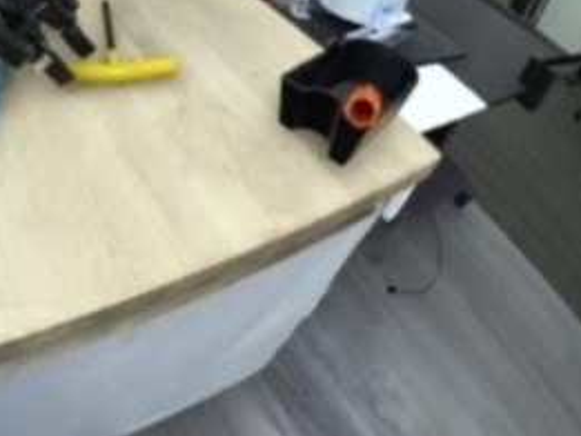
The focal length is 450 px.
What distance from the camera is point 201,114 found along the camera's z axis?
1.385 ft

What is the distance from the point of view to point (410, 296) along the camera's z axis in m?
1.442

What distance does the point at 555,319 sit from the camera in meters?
1.549

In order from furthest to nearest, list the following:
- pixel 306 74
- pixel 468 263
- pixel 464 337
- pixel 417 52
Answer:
pixel 468 263
pixel 464 337
pixel 417 52
pixel 306 74

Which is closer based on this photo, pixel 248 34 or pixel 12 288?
pixel 12 288

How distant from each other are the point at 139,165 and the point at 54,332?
0.160 meters

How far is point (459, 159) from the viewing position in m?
1.996

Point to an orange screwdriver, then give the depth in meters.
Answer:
(368, 105), 0.373 meters

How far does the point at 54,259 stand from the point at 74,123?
0.483ft

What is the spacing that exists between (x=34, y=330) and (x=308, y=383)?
101.6cm

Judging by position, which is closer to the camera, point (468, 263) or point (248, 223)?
point (248, 223)

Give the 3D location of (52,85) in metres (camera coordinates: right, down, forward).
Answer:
(-0.238, -0.130, 0.391)

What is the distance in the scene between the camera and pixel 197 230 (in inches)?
13.35

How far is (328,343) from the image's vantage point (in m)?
1.263

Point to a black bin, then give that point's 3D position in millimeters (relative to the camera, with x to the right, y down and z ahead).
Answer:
(317, 76), at (31, -147, 457)

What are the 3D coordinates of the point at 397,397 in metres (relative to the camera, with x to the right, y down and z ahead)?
(0.319, 0.516, 1.212)

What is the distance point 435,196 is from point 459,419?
28.12 inches

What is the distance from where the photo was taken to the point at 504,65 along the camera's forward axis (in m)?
1.076

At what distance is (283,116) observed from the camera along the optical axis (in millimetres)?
430
